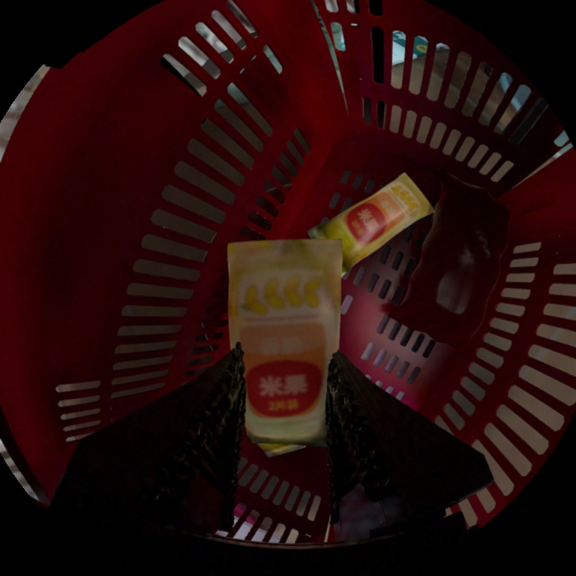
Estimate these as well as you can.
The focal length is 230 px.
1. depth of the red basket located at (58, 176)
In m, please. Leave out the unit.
0.044
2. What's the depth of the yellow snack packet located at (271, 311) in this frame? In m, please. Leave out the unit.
0.078
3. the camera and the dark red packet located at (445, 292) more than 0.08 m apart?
yes
